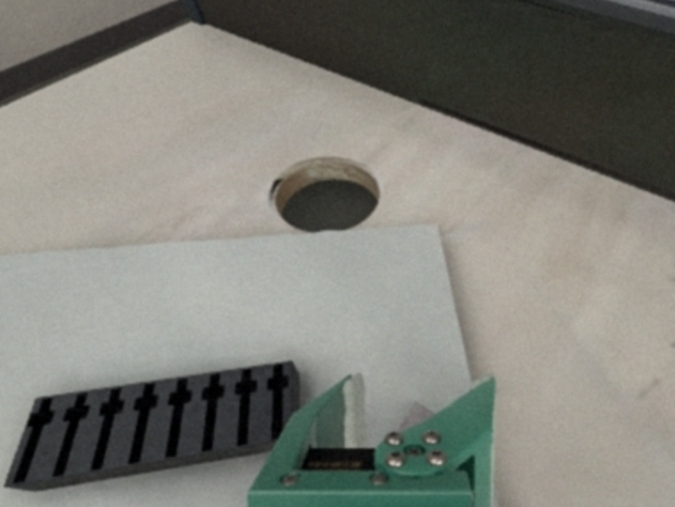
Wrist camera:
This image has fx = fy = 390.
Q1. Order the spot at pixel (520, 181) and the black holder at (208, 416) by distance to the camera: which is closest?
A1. the black holder at (208, 416)

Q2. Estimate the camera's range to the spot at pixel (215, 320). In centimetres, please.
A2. ~23.7 centimetres

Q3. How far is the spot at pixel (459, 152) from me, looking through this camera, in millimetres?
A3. ~330 millimetres

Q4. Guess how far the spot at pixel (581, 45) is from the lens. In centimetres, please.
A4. ~25.3 centimetres

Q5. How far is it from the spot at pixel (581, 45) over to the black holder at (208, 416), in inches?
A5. ~12.7 inches

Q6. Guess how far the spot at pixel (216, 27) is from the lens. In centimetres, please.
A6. ~51.4 centimetres

